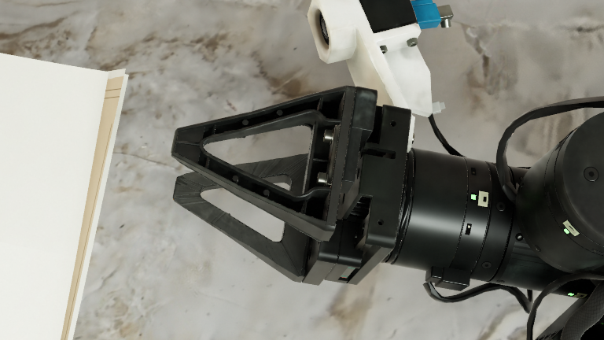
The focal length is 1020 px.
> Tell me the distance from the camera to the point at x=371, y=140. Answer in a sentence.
Judging by eye, the point at x=371, y=140 is 17.9 inches from the camera.
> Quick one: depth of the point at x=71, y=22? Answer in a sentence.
The point at x=71, y=22 lies at roughly 26.2 inches from the camera.
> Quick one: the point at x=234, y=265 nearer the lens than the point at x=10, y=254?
No.
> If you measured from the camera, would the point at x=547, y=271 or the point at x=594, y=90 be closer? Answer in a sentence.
Looking at the point at x=547, y=271 and the point at x=594, y=90, what sits nearer the lens is the point at x=547, y=271.
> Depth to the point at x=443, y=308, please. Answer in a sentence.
The point at x=443, y=308 is at a depth of 25.4 inches.
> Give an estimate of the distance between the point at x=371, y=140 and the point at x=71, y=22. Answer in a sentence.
The distance separating the point at x=371, y=140 and the point at x=71, y=22 is roughly 11.4 inches.
